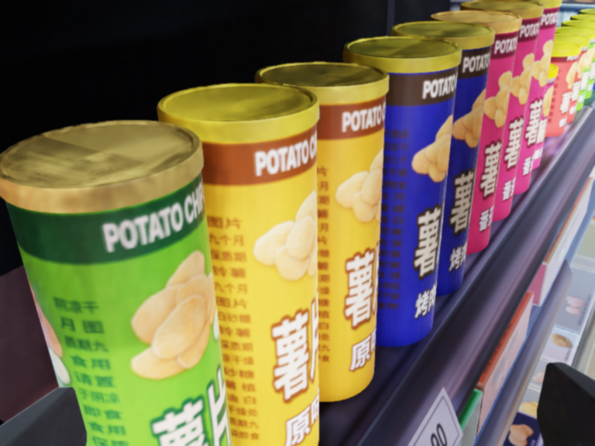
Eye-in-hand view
<question>Based on this photo, what's the distance between the spot at pixel [437, 221] and the spot at pixel [430, 166] in millimetres? Just the number.</question>
<answer>44</answer>
<question>Compared with the spot at pixel [437, 221], is the spot at pixel [304, 217] closer to the camera?</question>
<answer>Yes.</answer>
<question>What's the as-the-crow-flies distance from the spot at pixel [14, 317] to the spot at pixel [46, 80] in millimetres? Just the number.</question>
<answer>210</answer>
<question>Looking at this photo, what's the depth of the spot at pixel [584, 199] in millimetres? Just the number.</question>
<answer>1117</answer>
<question>How far is the spot at pixel [47, 220] from the spot at pixel [304, 217] in millimetres? Just the number.</question>
<answer>114</answer>
